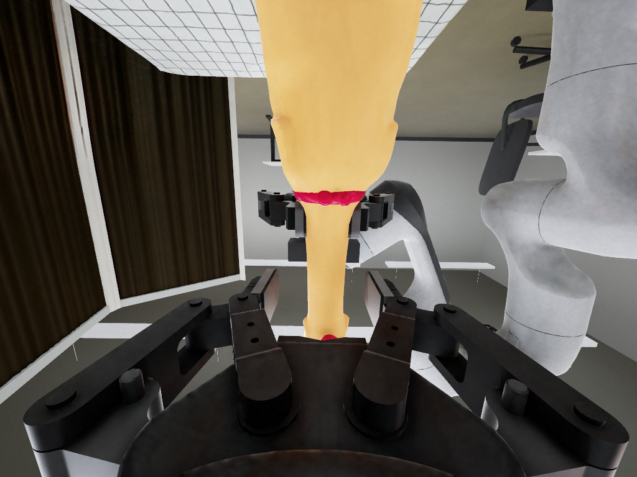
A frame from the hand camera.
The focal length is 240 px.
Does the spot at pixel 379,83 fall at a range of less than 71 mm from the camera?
Nope
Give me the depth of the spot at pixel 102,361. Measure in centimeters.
Around 7.0 cm
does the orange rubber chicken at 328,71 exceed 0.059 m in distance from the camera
Yep
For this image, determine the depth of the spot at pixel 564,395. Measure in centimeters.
Around 6.1 cm
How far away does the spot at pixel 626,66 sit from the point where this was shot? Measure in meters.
Around 0.300 m
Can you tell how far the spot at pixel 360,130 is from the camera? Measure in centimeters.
Around 11.4 cm
